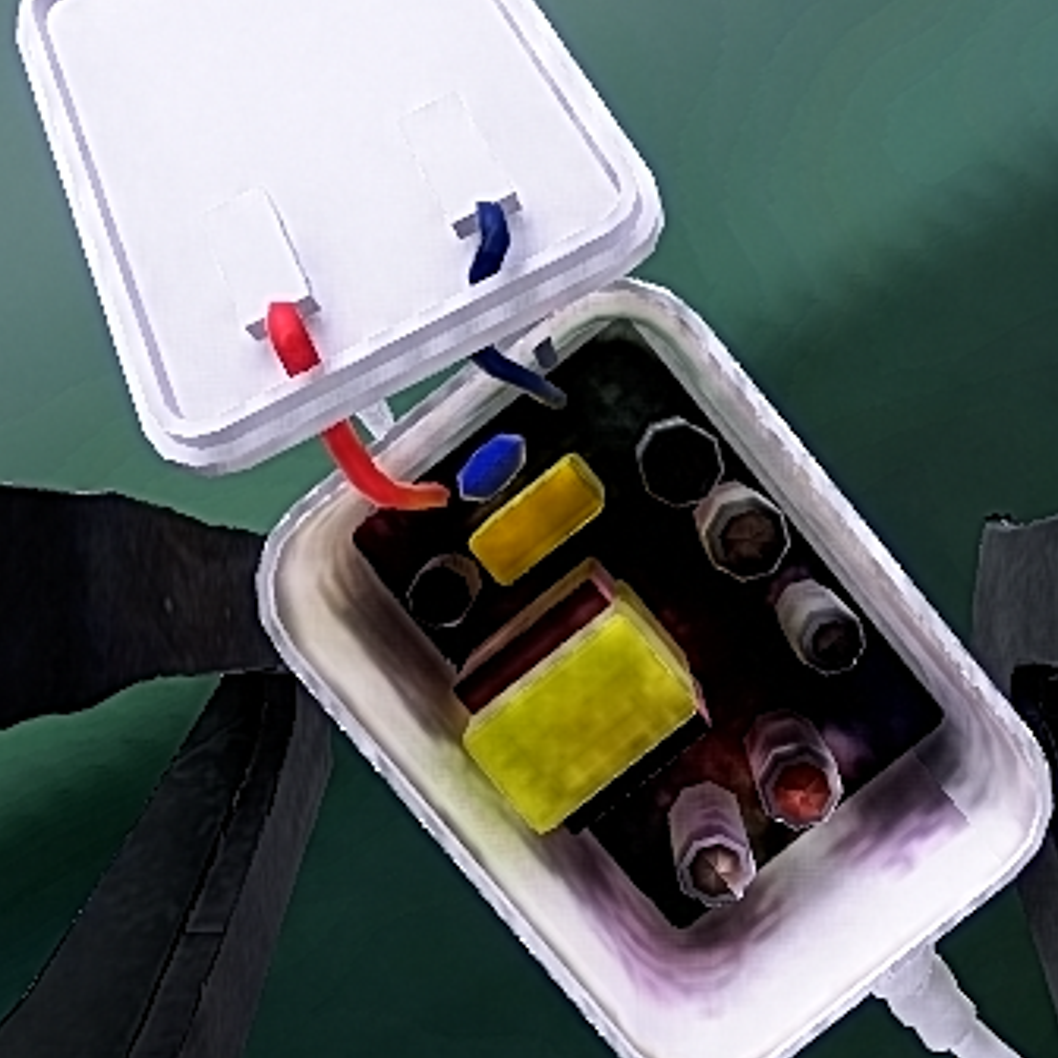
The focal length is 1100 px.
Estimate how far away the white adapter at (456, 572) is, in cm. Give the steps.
True size ≈ 3.4 cm
Edges: (299, 679), (746, 376)
Size in pixels = √((746 - 299)² + (679 - 376)²) = 540 px
Distance = focal length × true size / size in pixels = 1100 × 3.4 / 540 = 6.9 cm
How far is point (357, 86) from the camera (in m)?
0.07
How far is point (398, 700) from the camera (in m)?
0.08
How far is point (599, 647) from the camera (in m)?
0.07
